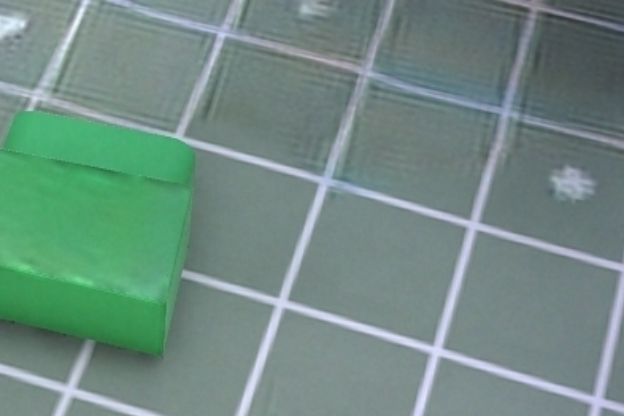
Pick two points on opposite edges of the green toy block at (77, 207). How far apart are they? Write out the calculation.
Real size ≈ 6.3 cm
Edge pixels: (49, 330), (98, 122)
Size in pixels = √((98 − 49)² + (330 − 122)²) = 214 px
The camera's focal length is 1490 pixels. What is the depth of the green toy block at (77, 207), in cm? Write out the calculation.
Distance from the camera = focal length × real size ÷ size in pixels = 1490 × 6.3 ÷ 214 = 43.9 cm
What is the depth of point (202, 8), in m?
0.505
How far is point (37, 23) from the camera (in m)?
0.499
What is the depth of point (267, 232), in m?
0.457
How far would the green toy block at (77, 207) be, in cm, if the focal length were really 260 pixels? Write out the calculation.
Distance from the camera = focal length × real size ÷ size in pixels = 260 × 6.3 ÷ 214 = 7.7 cm
